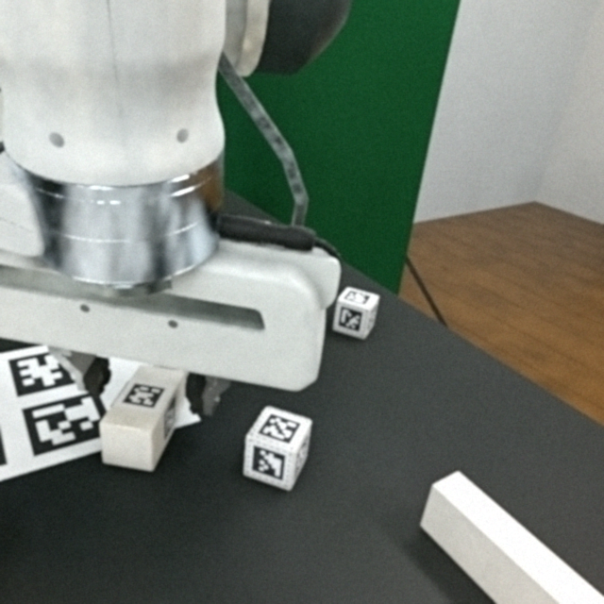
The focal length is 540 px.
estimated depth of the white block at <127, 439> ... 30.2cm
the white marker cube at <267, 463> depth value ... 30.6cm
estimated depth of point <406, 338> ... 47.8cm
